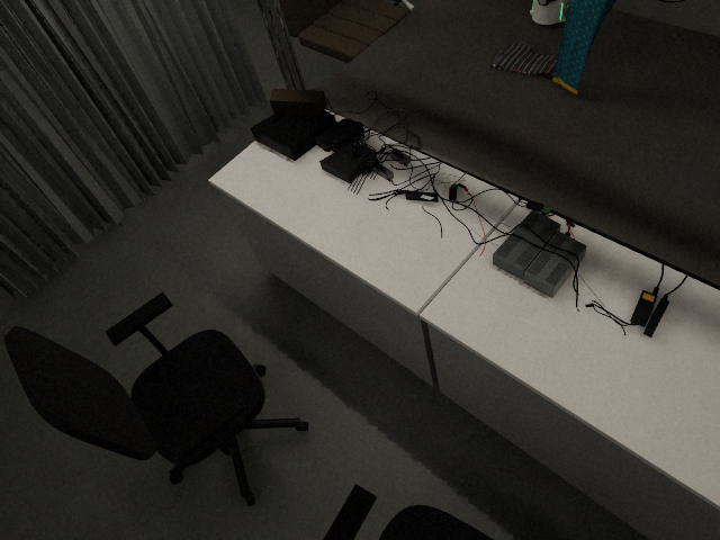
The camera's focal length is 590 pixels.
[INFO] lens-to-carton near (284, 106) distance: 2.61 m.
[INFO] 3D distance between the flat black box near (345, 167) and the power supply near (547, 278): 0.94 m.
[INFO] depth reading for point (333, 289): 2.54 m.
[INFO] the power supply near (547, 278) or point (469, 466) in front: The power supply near (547, 278).
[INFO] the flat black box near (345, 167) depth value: 2.41 m.
